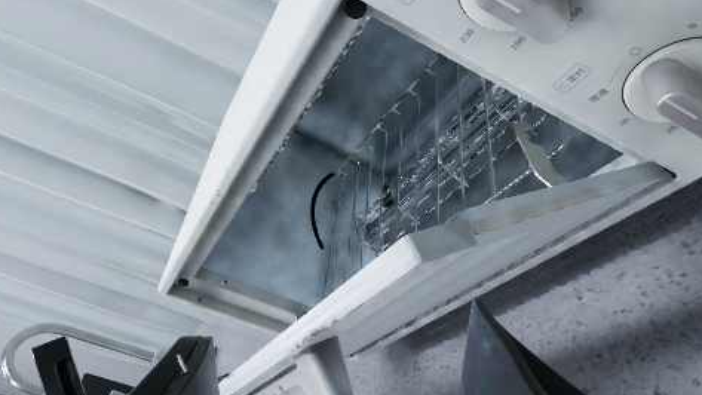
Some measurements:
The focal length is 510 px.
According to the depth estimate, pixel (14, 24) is 0.700 m from the camera.
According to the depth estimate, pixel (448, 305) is 0.337 m from the camera.
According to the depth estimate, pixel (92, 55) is 0.733 m from the camera.
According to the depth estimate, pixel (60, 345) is 0.279 m from the camera.
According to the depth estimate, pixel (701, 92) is 0.173 m from the camera.
